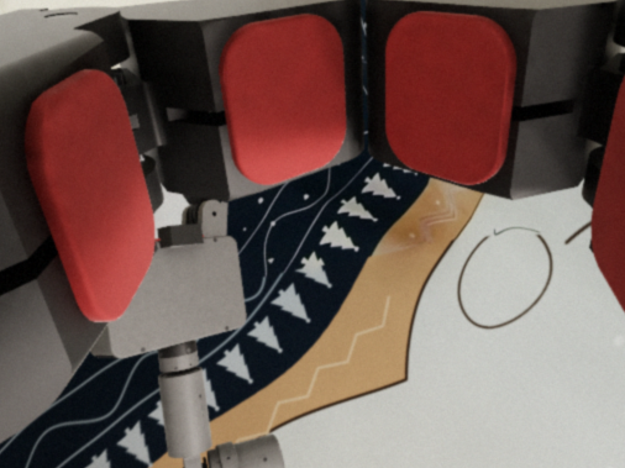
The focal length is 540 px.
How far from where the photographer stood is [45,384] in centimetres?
7.2

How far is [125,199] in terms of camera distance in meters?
0.086

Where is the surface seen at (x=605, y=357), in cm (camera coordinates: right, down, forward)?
(40.1, 16.9, 71.3)

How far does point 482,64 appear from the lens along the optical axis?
101mm

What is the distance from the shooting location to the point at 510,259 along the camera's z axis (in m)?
0.789

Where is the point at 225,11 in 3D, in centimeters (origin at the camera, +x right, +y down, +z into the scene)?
(-1.7, -4.5, 10.9)

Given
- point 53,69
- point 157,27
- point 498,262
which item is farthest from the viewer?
point 498,262

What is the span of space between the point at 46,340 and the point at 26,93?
3.1 centimetres

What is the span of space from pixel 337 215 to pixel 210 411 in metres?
0.360

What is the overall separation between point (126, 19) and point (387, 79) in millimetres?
55

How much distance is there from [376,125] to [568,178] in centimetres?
4.6

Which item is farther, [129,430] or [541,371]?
[129,430]

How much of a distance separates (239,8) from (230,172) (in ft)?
0.112

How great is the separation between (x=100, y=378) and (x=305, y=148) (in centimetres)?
85.5

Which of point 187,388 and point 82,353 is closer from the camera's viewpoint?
point 82,353

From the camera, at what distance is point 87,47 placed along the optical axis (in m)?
0.081

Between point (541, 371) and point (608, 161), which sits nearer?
point (608, 161)

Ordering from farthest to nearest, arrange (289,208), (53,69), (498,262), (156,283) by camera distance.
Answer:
(289,208) > (498,262) > (156,283) > (53,69)

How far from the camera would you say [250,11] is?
10.8 cm

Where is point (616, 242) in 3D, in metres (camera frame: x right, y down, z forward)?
(0.046, 0.001, 0.078)

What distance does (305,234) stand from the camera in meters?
0.890

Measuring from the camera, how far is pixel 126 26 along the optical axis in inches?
4.35

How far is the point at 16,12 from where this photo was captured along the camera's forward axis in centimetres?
11.1
